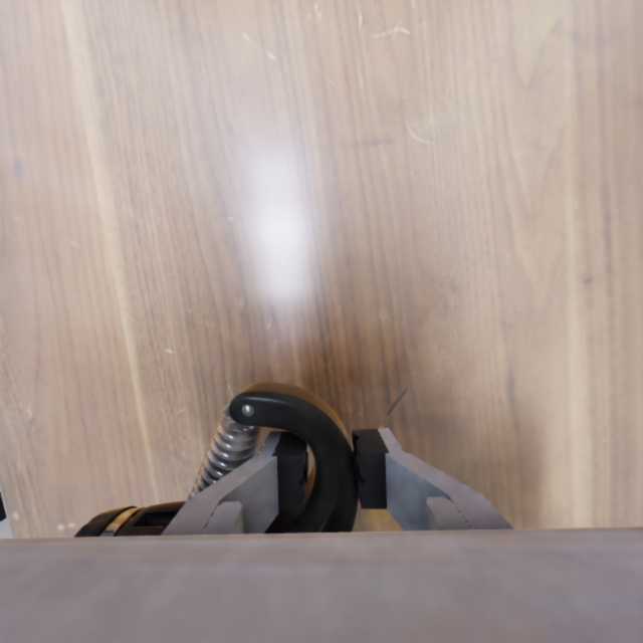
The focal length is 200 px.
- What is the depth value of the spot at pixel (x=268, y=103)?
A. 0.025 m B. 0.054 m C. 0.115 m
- C. 0.115 m
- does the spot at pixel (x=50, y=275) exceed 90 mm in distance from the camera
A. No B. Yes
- B. Yes
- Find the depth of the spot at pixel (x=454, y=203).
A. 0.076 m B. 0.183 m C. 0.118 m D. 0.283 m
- C. 0.118 m
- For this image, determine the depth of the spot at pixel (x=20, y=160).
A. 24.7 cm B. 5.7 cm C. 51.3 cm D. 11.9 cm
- D. 11.9 cm
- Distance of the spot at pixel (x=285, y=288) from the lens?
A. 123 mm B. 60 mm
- A. 123 mm
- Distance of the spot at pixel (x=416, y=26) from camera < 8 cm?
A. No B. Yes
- A. No
